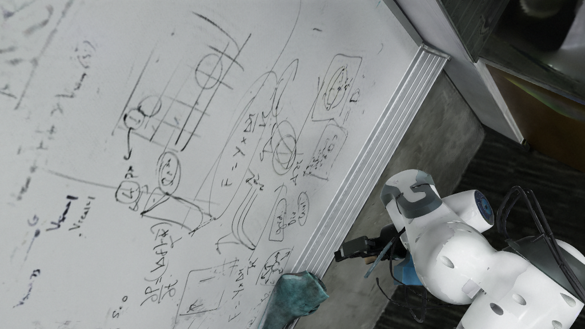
**What's the camera's distance to the marker sketch at (187, 317)? Report lengths in m. Reply in plain English.**
1.42 m from the camera.

**What's the camera's distance to pixel (420, 76)? Report lengths in m. Reply in plain English.**
1.69 m from the camera.

**What's the camera's distance to pixel (265, 180)? Report lengths in m. Reply in plain English.**
1.42 m from the camera.

**What's the camera's distance to pixel (225, 19)? Report lengths in m. Reply in plain English.**
1.11 m from the camera.

**What's the camera's distance to pixel (285, 111)? Report lengths in m. Reply in plain English.**
1.36 m from the camera.

**What's the camera's distance to pixel (352, 9)? Report lengths in m. Reply in plain English.**
1.38 m from the camera.

**Would you say pixel (348, 95) lies more than 0.79 m from where the camera is? (yes/no)**
Yes.

**Work out how far pixel (429, 87) is from the camera's viewpoint. Report lengths in m. Reply in plain English.**
1.67 m.

